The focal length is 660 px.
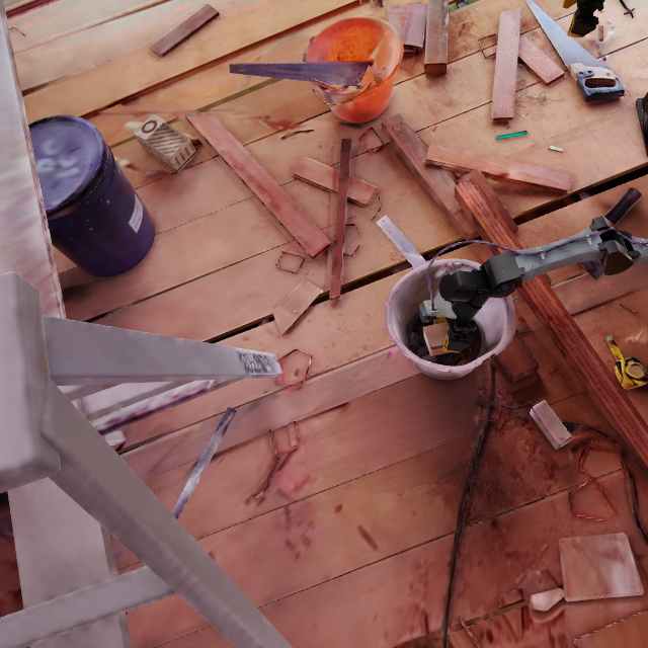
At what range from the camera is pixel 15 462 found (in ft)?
1.47

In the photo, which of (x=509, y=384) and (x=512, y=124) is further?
(x=512, y=124)

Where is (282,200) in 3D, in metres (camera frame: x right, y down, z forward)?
(-0.121, -0.363, 1.958)

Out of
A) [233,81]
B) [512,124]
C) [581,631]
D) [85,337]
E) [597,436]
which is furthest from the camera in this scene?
[233,81]

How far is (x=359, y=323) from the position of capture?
1781 millimetres

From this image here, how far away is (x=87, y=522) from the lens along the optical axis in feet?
3.31

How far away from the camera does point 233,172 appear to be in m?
2.05

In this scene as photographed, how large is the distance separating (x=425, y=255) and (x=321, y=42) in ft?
2.39

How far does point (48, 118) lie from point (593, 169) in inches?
58.53

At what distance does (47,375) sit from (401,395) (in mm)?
1255

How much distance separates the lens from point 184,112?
217.6 cm

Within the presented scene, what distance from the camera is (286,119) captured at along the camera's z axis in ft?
6.88

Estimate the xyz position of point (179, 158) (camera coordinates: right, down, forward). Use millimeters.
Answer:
(-446, -512, 2049)

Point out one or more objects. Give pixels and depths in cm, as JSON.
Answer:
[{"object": "hand saw", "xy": [573, 57], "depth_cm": 199.8}, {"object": "stepladder", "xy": [112, 365], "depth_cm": 67.6}, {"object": "small white block", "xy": [555, 429], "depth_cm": 154.0}]

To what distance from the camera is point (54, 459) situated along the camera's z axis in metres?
0.47

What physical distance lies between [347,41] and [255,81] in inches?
13.51

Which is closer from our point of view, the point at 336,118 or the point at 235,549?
the point at 235,549

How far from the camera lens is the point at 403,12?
217.0cm
